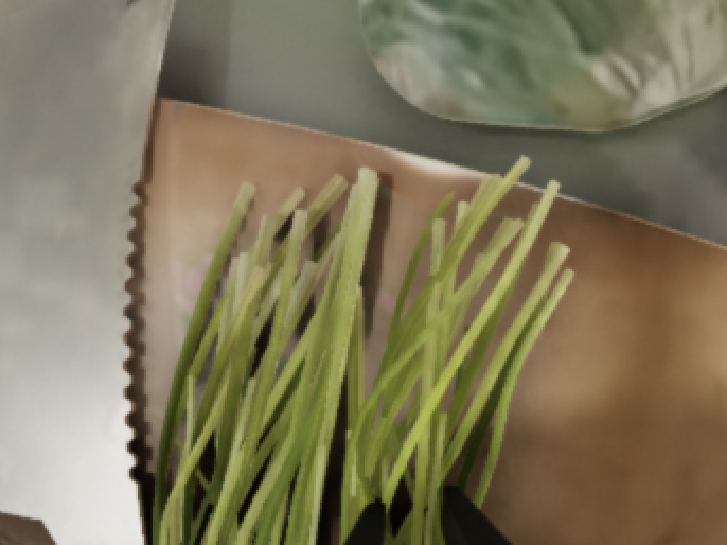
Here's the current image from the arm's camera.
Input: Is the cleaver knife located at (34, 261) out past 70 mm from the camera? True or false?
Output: True.
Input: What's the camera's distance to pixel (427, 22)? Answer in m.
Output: Relative to the camera, pixel (427, 22) sits at a depth of 0.114 m.
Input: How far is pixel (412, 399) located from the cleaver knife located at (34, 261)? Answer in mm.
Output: Taking depth into account, pixel (412, 399) and the cleaver knife located at (34, 261) are 114 mm apart.
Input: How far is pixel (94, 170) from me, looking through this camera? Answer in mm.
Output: The distance between the lens and pixel (94, 170) is 128 mm.
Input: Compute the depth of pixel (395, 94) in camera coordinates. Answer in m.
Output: The estimated depth of pixel (395, 94) from the camera is 0.162 m.
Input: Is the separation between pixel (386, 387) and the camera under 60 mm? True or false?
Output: False.
